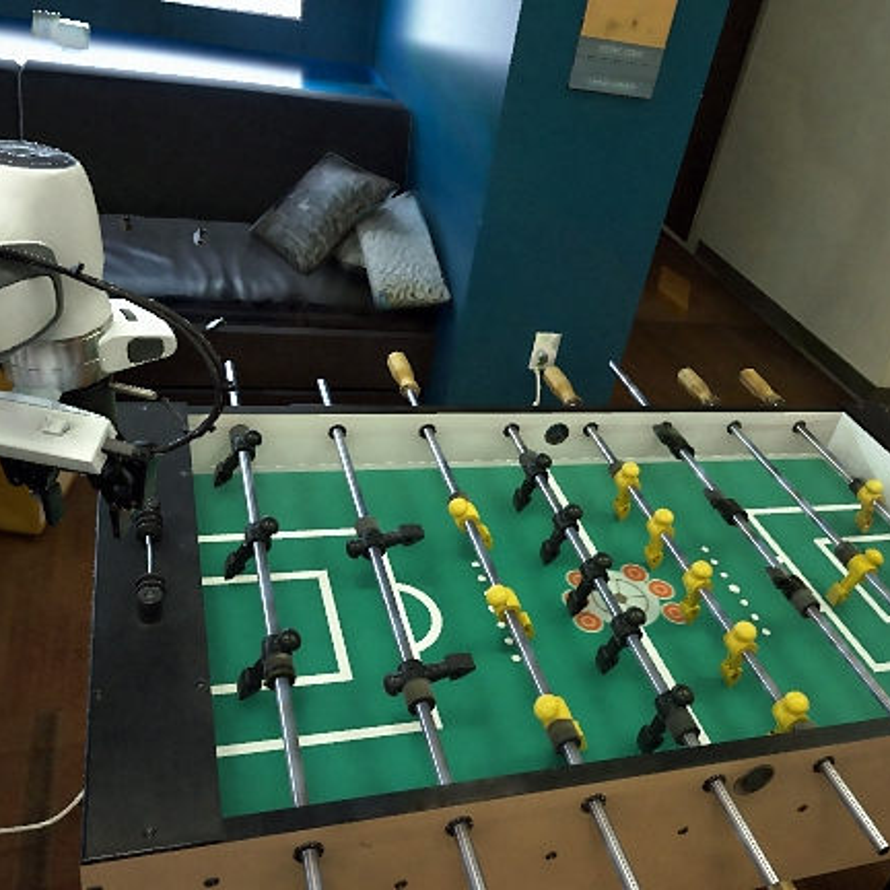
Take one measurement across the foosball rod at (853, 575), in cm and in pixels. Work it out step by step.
Real span ≈ 10.8 cm
Edge pixels: (828, 601), (877, 552)
Span in pixels = √((877 - 828)² + (601 - 552)²) = 69 px
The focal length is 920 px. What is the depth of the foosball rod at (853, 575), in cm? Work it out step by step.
Distance from the camera = focal length · real span / span in pixels = 920 · 10.8 / 69 = 144.0 cm
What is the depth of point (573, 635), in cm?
128.8
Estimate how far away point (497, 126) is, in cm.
229.4
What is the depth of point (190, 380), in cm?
260.4
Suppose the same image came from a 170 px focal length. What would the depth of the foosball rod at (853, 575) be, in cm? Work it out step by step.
Distance from the camera = focal length · real span / span in pixels = 170 · 10.8 / 69 = 26.6 cm
